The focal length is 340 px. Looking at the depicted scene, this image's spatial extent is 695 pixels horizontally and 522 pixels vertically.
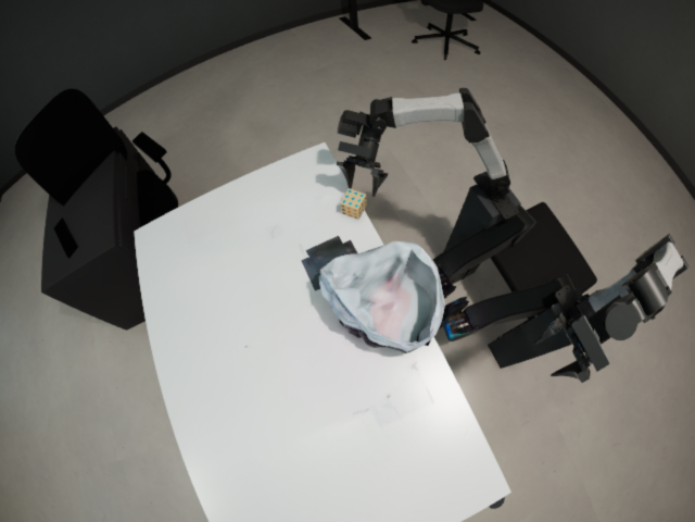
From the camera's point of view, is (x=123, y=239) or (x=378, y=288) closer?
(x=378, y=288)

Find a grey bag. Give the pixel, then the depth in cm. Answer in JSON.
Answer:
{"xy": [366, 296], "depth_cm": 88.3}

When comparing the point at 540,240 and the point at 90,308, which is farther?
the point at 90,308

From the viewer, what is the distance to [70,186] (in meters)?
1.23

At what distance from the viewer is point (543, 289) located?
103.5 cm

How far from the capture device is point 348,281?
84.0 centimetres

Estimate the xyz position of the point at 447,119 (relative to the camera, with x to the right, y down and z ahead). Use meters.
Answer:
(0.257, -0.363, 0.782)

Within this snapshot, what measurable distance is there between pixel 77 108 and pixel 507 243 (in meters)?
1.95

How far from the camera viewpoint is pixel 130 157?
150.6cm

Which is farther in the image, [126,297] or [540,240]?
[126,297]

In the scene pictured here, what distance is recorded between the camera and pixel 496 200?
107.5cm

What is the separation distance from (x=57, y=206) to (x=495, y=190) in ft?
6.55

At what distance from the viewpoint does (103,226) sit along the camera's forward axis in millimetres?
1152

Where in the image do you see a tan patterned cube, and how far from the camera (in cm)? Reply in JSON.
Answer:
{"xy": [349, 207], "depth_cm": 95.1}

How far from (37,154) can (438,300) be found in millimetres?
1743

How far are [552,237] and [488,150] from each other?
631mm

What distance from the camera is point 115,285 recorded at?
1.31 meters

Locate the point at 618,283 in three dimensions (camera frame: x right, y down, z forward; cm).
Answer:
(69.4, 5.7, 66.4)

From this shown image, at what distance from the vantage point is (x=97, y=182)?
49.94 inches
